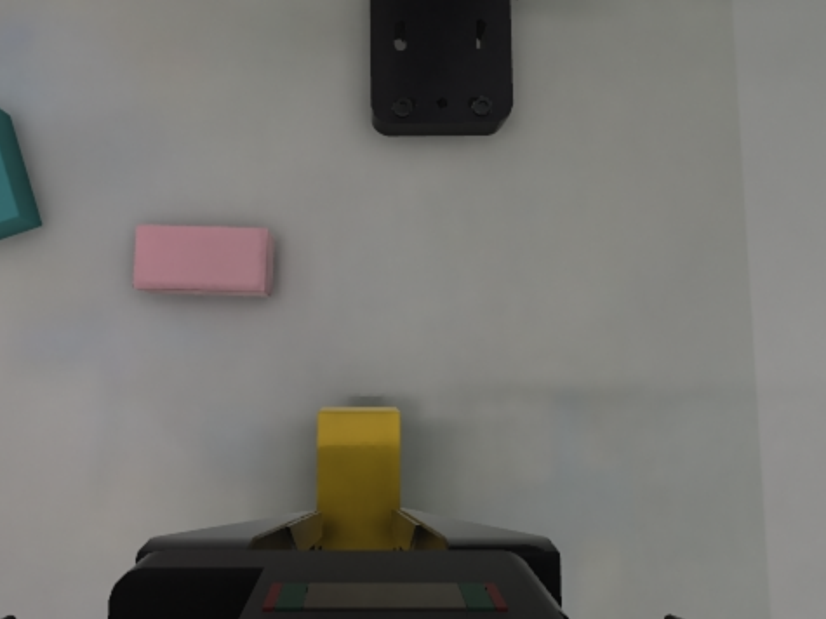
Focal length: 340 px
Test: the pink block at pixel (240, 265) width greater than 0.02 m?
Answer: yes
Give me the longest visible dimension of the pink block at pixel (240, 265).
Answer: 0.065 m
